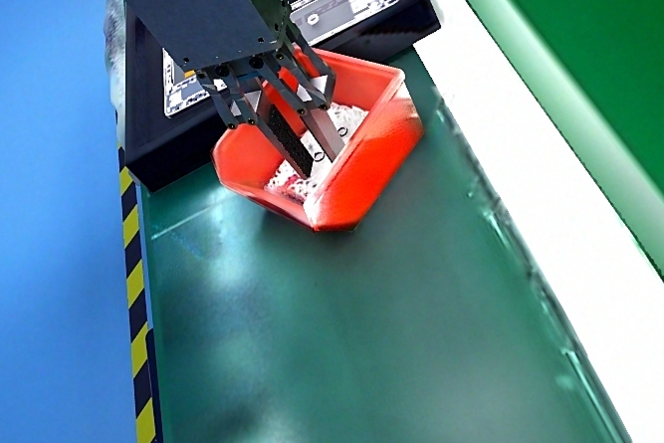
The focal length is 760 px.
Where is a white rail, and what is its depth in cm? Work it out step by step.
Position in the image: (563, 207)
Edges: (523, 236), (602, 192)
Apparent span = sqrt((602 - 523)^2 + (236 - 192)^2) = 90 px
Real span ≈ 6.0 cm
Distance = focal length * real span / apparent span = 760 * 6.0 / 90 = 50.7 cm
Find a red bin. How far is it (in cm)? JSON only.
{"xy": [237, 153], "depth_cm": 65.3}
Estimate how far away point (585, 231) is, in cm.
50.8
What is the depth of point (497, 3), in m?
0.74
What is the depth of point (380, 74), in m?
0.60
